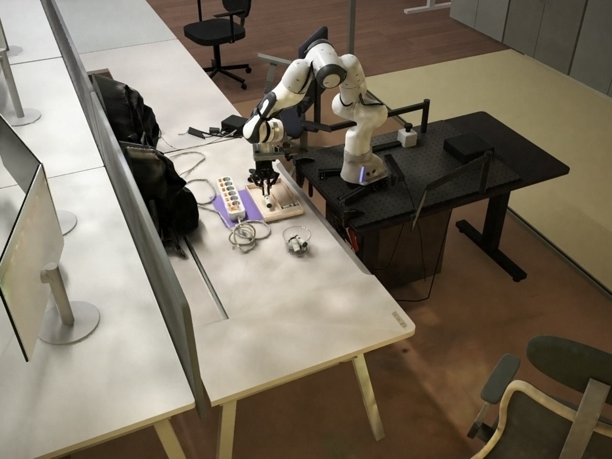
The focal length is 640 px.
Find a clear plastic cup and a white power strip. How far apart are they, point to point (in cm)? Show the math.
Clear plastic cup: pixel (298, 229), depth ≈ 264.0 cm
White power strip: pixel (226, 194), depth ≈ 289.2 cm
Difference across the image ≈ 36.3 cm
Depth difference = 289.2 − 264.0 = 25.2 cm
Straight-line distance = √(difference across the image² + depth difference²) = √(36.3² + 25.2²) = 44.2 cm
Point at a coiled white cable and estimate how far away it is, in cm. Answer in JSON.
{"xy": [239, 227], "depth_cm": 260.0}
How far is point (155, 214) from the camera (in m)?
2.517
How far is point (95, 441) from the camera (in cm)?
191.5
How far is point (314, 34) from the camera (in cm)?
392.8
